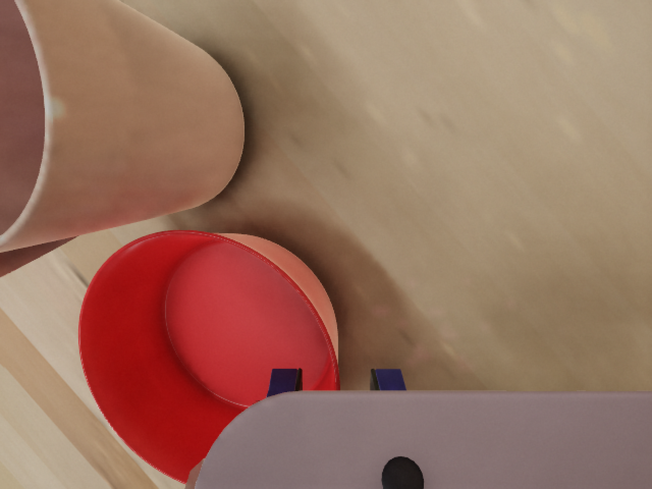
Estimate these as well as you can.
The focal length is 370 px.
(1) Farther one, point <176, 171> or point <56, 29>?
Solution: Between point <176, 171> and point <56, 29>, the one lying at greater depth is point <176, 171>.
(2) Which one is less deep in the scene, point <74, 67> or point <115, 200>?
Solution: The nearer to the camera, of point <74, 67> and point <115, 200>, is point <74, 67>.
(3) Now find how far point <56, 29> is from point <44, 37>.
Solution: The straight-line distance between point <44, 37> and point <56, 29> is 0.5 cm.
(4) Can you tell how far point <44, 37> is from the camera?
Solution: The camera sees point <44, 37> at a depth of 7.6 cm.
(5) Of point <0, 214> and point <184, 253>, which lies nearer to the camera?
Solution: From the camera's viewpoint, the closer of point <0, 214> and point <184, 253> is point <0, 214>.
